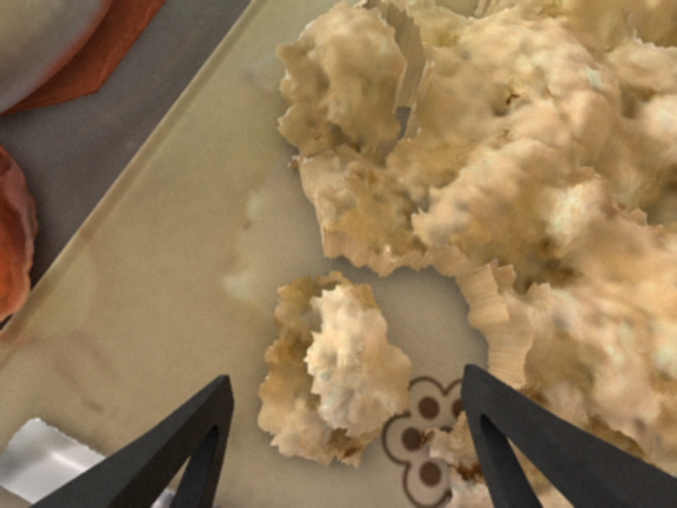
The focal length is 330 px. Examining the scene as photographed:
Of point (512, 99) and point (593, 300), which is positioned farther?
point (512, 99)

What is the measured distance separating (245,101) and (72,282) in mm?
137

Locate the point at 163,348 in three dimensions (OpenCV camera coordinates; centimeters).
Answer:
(-8.5, 4.6, 16.0)

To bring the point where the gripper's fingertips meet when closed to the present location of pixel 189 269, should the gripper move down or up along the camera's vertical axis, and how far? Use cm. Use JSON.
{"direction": "up", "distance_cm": 3.6}

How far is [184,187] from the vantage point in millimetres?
184

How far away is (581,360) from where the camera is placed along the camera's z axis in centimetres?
12.9

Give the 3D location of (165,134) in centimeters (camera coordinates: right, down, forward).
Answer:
(-10.1, -7.0, 19.2)

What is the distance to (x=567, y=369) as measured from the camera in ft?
0.431

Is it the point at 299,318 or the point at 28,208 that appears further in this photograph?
the point at 28,208

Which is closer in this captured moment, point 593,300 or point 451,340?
point 593,300

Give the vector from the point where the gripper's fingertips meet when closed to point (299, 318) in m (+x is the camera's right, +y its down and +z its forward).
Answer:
(-0.019, -0.017, 0.028)

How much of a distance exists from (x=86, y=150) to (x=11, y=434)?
5.84 inches

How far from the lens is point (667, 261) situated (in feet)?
0.435

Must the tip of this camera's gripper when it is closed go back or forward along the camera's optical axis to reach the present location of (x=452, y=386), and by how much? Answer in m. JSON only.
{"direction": "forward", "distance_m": 0.046}

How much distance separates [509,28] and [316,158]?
11.9 cm

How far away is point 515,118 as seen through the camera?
15.4 centimetres

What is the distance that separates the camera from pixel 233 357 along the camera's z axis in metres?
0.159

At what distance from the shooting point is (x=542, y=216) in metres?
0.140

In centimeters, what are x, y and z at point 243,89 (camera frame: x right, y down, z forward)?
(-5.8, -10.1, 20.3)

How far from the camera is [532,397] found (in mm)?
132

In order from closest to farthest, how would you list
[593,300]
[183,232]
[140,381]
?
[593,300] → [140,381] → [183,232]

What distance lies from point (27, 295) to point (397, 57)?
8.00 inches

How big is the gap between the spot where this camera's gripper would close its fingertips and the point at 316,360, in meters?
0.017

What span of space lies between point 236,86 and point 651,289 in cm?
23.3

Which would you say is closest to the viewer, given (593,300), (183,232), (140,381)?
(593,300)

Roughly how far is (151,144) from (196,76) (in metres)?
0.052

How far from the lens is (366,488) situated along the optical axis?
145 millimetres
